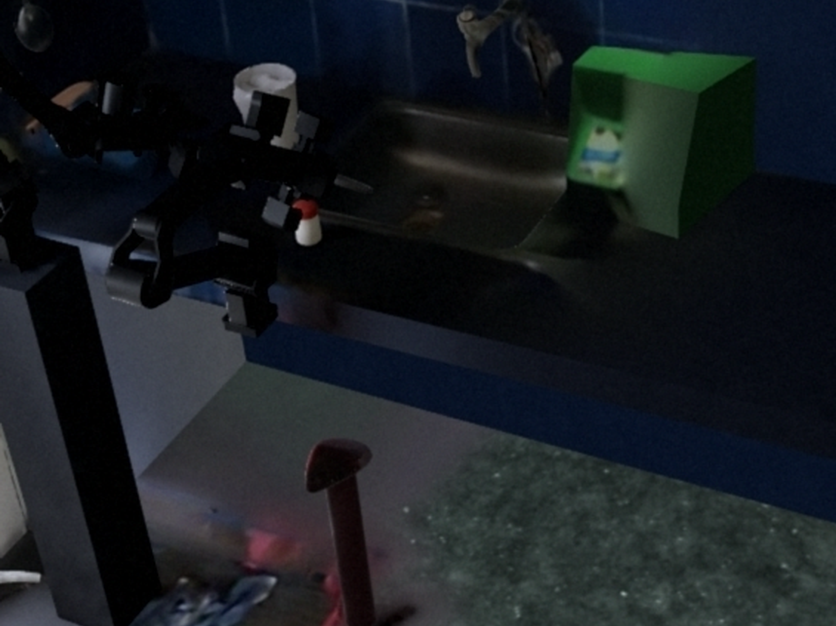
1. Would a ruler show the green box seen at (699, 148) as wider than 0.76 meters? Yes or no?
No
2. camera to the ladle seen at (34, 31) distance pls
~2.88 meters
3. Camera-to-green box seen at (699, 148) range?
~2.75 meters
